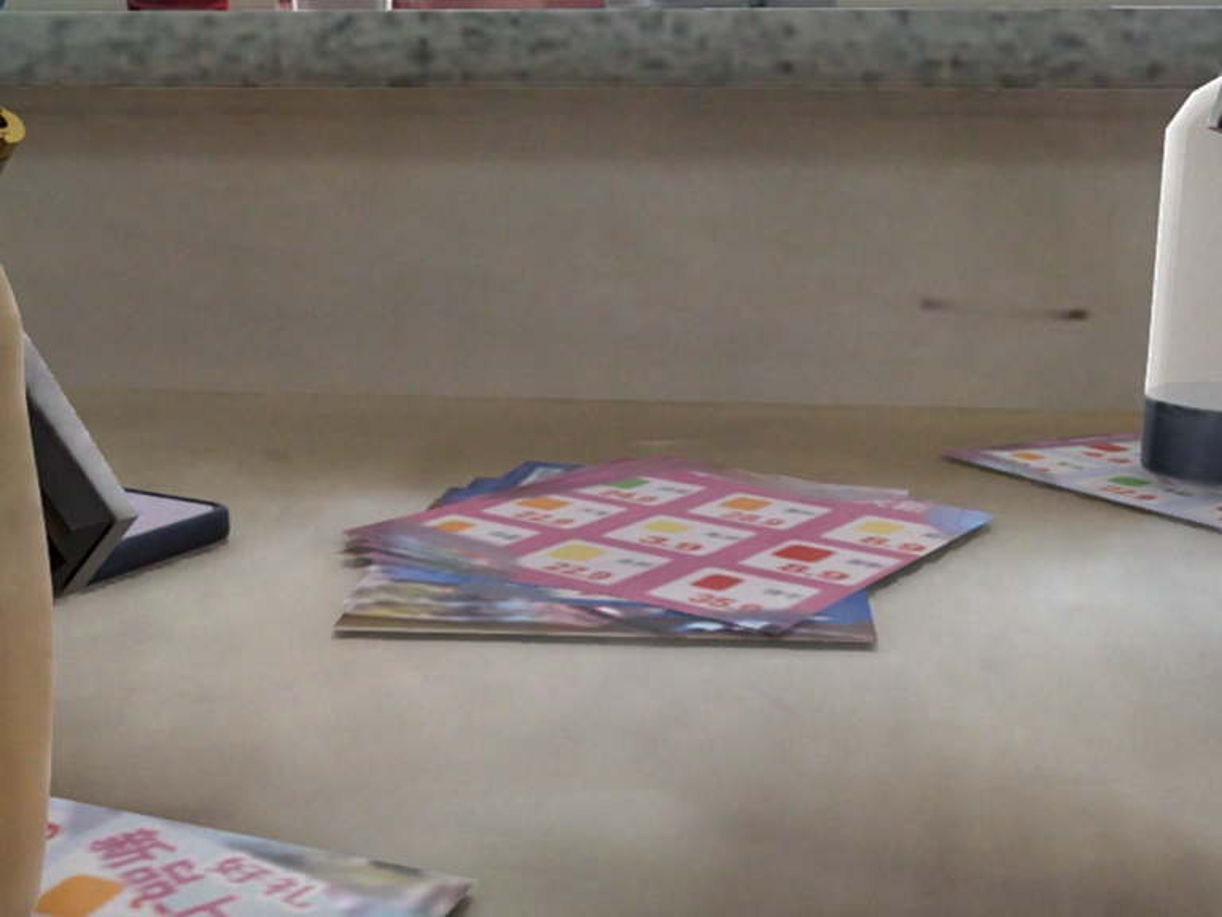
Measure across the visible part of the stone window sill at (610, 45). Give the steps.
Actual size: about 3.2 cm
Endpoints: (610, 9), (610, 89)
Apparent size = 89 - 9 = 80 px
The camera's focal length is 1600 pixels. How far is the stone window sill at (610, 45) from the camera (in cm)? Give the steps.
Distance = focal length * actual size / apparent size = 1600 * 3.2 / 80 = 64.0 cm
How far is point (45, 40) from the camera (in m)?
0.68
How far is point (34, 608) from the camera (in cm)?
22.2
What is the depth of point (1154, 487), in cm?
53.3
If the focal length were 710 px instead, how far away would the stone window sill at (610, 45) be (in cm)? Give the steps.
Distance = focal length * actual size / apparent size = 710 * 3.2 / 80 = 28.4 cm
